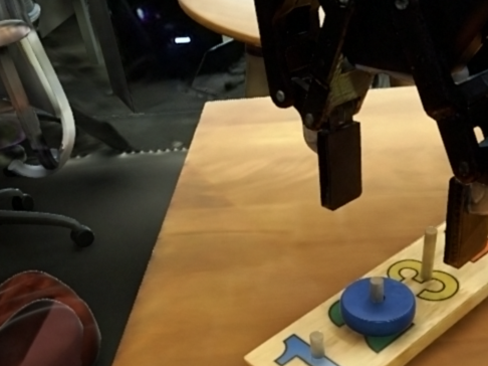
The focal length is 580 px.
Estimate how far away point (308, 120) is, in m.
0.247
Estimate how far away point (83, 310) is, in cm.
142.4
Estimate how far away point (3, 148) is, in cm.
155.0
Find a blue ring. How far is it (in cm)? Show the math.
Pixel: (351, 302)
Opposite edges: (339, 306), (416, 306)
Apparent span = 416 − 339 = 77 px
True span ≈ 3.8 cm
Distance from the camera = focal length × true span / apparent span = 580 × 3.8 / 77 = 28.6 cm
